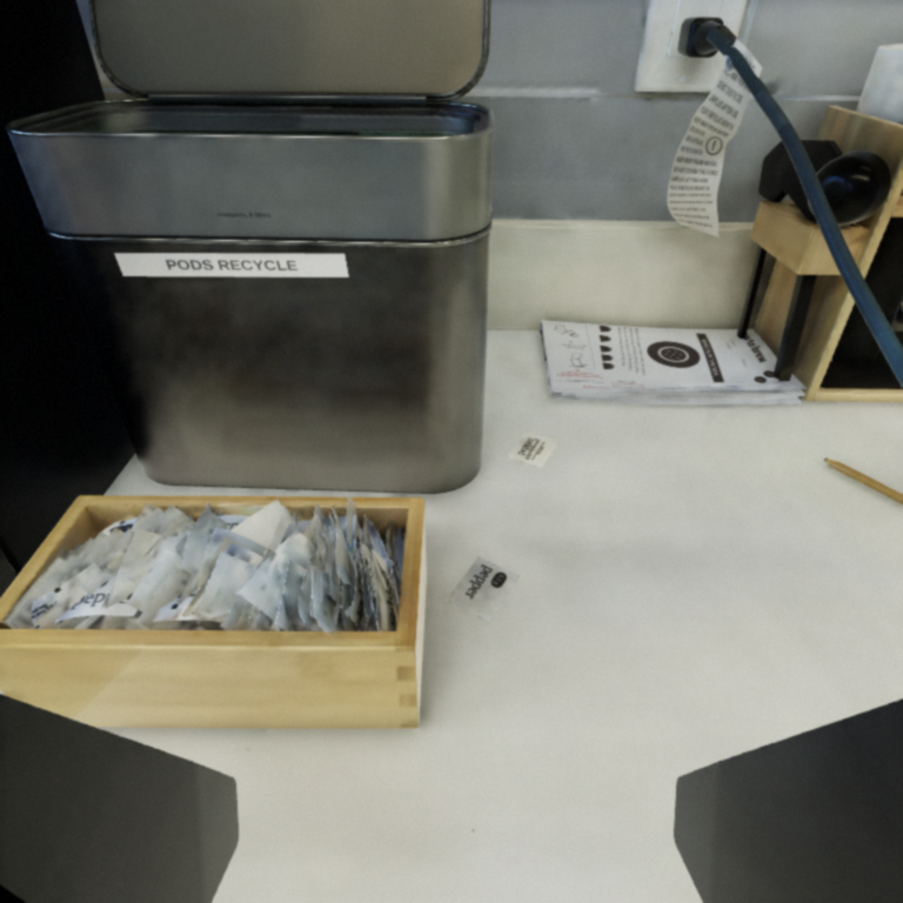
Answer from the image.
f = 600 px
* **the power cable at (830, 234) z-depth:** 0.325 m
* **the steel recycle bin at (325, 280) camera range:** 0.313 m
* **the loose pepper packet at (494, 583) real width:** 0.027 m
